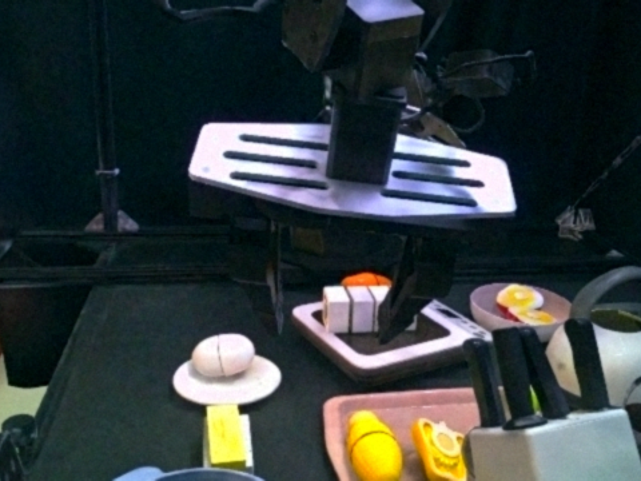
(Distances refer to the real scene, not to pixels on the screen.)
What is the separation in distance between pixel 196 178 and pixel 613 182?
0.92 meters

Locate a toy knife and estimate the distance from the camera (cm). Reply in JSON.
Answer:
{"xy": [480, 369], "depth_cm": 42.0}

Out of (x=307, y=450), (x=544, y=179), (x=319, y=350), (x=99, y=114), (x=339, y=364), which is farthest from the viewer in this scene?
(x=544, y=179)

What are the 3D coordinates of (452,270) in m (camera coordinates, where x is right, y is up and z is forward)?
(0.064, -0.015, 0.341)

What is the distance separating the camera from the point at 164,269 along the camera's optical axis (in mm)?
907

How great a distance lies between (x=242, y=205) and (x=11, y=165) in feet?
2.87

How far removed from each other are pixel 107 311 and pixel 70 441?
0.845 feet

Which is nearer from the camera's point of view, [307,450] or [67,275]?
[307,450]

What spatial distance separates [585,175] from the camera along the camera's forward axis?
3.702 ft

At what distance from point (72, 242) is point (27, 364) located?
0.24m

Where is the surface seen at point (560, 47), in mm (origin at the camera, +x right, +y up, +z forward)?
(370, 298, 1074)

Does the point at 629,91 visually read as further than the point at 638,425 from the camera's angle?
Yes

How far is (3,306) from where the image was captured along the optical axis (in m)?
1.11

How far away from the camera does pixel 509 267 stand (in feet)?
3.22

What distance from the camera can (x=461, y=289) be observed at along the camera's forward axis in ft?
3.02

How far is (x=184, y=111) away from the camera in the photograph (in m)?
1.03

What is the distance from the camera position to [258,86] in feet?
3.48

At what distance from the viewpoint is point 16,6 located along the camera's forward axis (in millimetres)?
1035

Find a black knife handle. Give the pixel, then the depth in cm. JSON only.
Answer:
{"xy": [590, 372], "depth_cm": 40.4}
